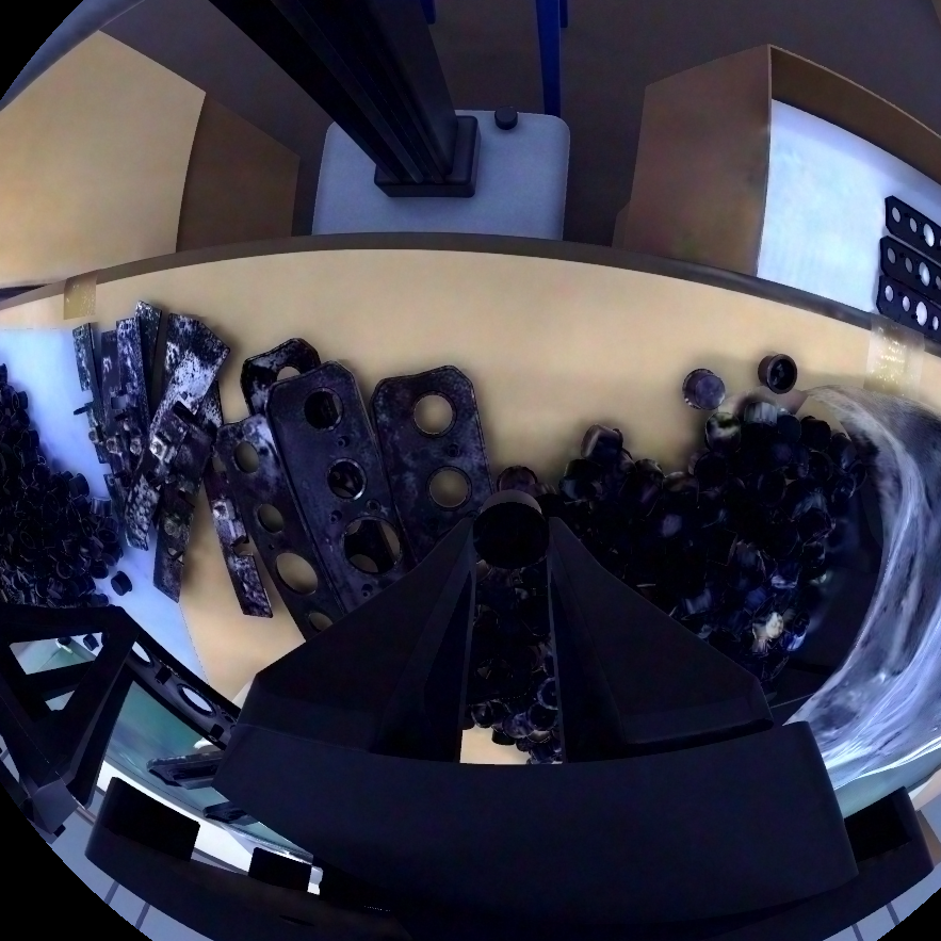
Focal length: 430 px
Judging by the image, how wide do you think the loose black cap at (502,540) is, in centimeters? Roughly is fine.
Approximately 2 centimeters.
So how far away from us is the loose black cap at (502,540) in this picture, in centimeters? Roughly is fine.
Approximately 12 centimeters.
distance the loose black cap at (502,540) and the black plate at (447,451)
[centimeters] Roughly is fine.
Approximately 9 centimeters.
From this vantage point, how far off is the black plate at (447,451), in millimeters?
Approximately 199 millimeters.
